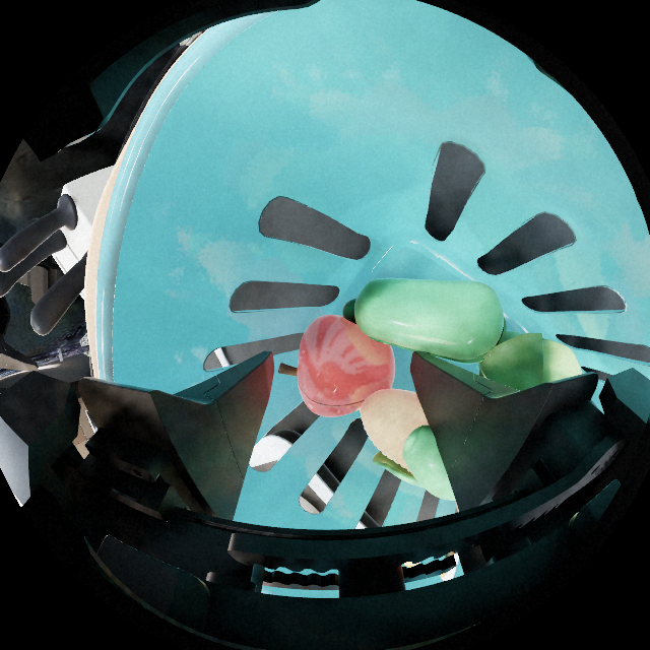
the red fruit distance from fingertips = 0.5 inches
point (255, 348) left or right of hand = Left
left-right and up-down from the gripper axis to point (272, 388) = Left by 1.5 inches and down by 1.0 inches
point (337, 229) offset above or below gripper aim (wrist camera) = Up by 2.4 inches
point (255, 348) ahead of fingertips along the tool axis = 3.1 inches
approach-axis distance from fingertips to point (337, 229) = 2.5 inches
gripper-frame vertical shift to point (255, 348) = Down by 1.2 inches
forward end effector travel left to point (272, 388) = 0.6 inches
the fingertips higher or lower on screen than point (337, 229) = Lower
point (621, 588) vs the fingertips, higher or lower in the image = Lower
